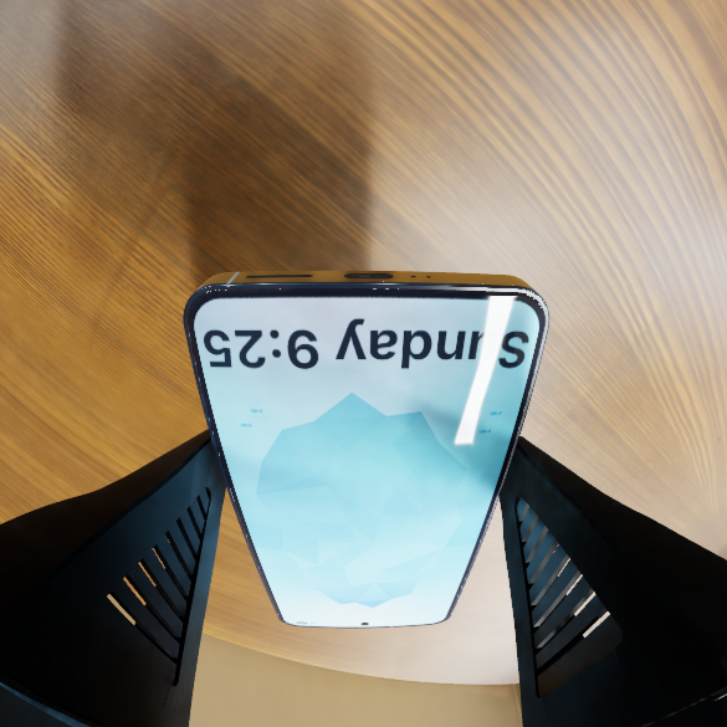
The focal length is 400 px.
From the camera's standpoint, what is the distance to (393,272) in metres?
0.071

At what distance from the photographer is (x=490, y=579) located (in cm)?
30.3

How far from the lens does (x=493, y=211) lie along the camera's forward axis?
0.148 metres

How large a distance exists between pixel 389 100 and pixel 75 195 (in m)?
0.143

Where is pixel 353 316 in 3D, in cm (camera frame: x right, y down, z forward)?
(-0.2, -0.8, 6.9)

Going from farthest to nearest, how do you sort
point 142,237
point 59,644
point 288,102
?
point 142,237, point 288,102, point 59,644

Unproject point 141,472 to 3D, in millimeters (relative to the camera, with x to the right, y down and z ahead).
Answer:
(-42, 21, 65)

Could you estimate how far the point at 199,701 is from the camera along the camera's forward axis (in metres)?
0.302

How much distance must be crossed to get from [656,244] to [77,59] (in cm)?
28.5

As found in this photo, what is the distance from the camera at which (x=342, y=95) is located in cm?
12.4

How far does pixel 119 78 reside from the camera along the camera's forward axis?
0.111 m

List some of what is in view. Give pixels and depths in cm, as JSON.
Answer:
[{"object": "phone", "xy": [402, 385], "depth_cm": 7.7}]

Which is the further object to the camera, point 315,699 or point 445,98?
point 315,699

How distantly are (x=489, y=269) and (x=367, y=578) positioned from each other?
0.428 feet

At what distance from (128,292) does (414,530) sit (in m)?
0.157

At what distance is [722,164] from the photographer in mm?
129

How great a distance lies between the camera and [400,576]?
11.7 centimetres
